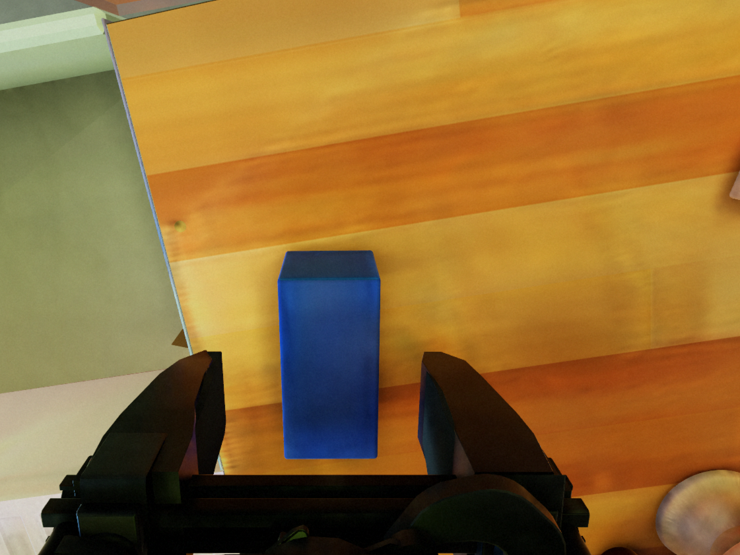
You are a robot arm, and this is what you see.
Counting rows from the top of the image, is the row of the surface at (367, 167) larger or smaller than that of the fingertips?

Smaller

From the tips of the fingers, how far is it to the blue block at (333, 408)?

0.019 m

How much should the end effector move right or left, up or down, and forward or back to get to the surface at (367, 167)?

0.015 m right, 0.056 m up and 0.042 m forward

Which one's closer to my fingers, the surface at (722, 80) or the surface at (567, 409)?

The surface at (567, 409)

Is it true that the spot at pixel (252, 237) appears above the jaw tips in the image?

Yes

